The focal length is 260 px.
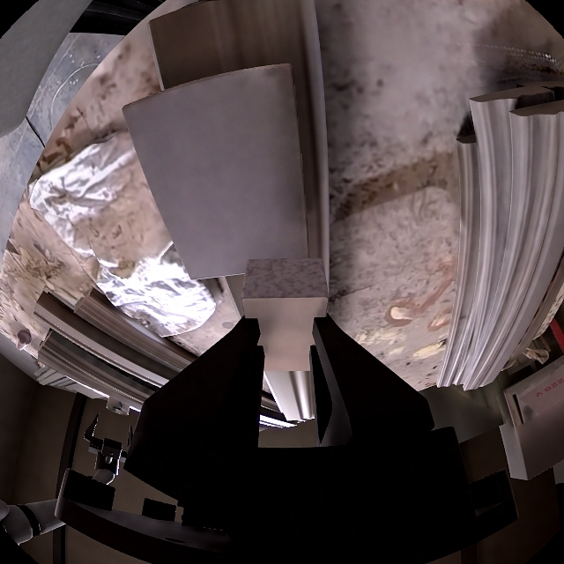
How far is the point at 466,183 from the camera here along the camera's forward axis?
161 millimetres

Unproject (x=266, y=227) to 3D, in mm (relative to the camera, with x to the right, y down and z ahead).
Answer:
(-7, -26, 119)

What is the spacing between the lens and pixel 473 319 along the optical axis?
0.274 metres

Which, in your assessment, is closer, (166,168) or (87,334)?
(166,168)

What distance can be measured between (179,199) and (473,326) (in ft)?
1.221

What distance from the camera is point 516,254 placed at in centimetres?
16.1

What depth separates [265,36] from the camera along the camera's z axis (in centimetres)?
7.4

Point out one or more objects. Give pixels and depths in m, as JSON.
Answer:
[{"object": "long grey strips", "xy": [70, 359], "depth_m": 0.305}, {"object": "long grey moulding", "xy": [61, 317], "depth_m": 0.239}, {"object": "grey block", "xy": [215, 166], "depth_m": 0.096}, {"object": "small rectangular block", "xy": [289, 307], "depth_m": 0.089}]

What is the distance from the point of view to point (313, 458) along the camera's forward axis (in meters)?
0.039

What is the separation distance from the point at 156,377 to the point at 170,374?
2.3 cm

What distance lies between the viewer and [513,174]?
0.120 meters

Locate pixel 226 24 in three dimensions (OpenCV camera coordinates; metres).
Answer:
(-0.024, -0.112, 0.069)

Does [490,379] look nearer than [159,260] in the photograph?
No

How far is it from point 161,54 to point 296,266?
0.379ft

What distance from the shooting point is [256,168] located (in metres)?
0.097

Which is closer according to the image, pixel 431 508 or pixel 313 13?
pixel 431 508

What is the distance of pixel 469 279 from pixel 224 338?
28.6 cm

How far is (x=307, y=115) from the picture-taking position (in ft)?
0.352
